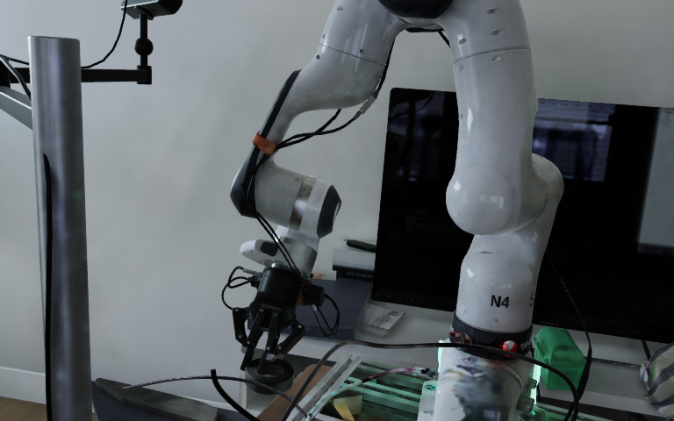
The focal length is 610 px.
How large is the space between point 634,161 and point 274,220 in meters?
0.954

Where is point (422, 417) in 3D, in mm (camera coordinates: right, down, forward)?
(123, 298, 877)

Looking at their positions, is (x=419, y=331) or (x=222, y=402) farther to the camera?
(x=222, y=402)

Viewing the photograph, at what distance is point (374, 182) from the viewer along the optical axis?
1835 mm

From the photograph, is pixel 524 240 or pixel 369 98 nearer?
pixel 524 240

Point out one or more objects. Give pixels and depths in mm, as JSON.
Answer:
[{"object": "flat rectangular packet", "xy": [376, 314], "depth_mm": 1653}]

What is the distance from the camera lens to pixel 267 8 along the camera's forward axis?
178.4cm

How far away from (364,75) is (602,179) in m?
0.844

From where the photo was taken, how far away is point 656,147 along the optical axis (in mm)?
1460

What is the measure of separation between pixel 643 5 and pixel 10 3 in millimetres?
1872

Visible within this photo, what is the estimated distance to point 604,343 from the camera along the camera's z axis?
5.231ft

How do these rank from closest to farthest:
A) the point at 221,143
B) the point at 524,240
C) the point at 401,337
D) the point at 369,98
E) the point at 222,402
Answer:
the point at 524,240 < the point at 369,98 < the point at 401,337 < the point at 221,143 < the point at 222,402

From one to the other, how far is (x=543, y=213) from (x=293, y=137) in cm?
40.2

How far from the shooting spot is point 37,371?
7.290 feet

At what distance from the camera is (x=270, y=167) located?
100.7cm

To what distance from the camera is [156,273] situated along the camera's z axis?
2042mm

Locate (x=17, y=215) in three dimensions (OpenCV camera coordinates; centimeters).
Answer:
(-109.7, 1.7, 209.6)

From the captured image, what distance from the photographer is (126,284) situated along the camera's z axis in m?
2.073
